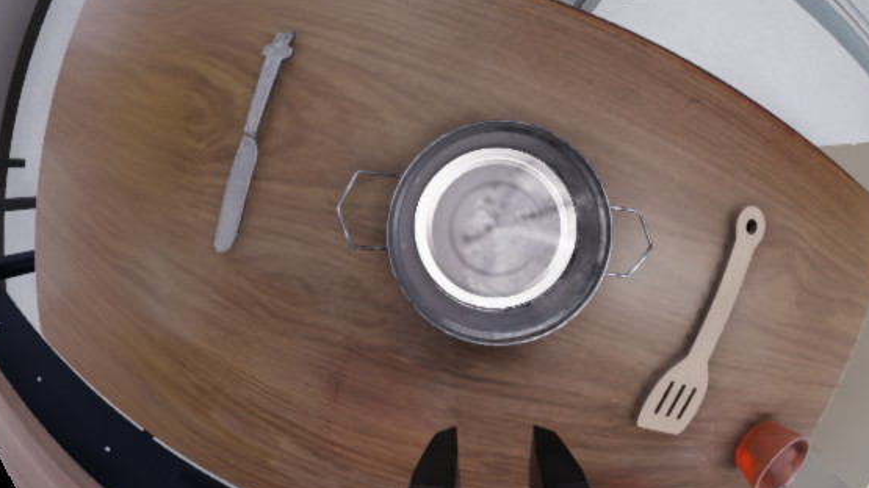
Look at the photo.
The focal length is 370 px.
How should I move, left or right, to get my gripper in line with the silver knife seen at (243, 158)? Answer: left
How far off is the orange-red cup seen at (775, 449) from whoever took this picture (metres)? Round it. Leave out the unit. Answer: 0.17
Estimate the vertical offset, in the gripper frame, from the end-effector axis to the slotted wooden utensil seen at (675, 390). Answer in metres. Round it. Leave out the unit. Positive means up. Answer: -0.02
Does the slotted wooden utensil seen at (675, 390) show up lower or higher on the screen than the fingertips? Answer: higher
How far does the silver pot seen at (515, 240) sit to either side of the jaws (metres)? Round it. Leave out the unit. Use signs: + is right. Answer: +0.01
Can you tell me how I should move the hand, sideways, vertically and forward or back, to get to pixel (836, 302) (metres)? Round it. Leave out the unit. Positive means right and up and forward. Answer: (+0.29, +0.01, +0.08)
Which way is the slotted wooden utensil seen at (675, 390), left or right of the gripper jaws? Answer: right
